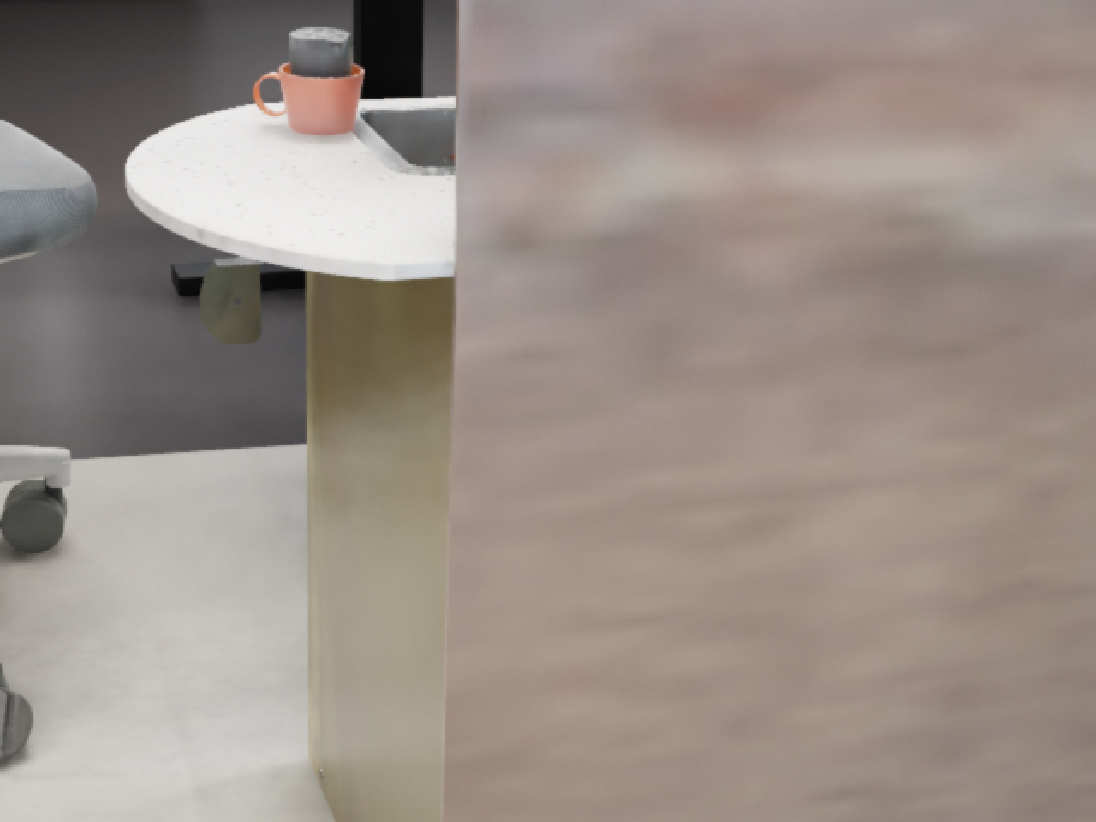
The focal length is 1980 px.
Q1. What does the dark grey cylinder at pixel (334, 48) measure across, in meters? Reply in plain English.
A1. A gripper closing on the dark grey cylinder at pixel (334, 48) needs an opening of about 0.04 metres.

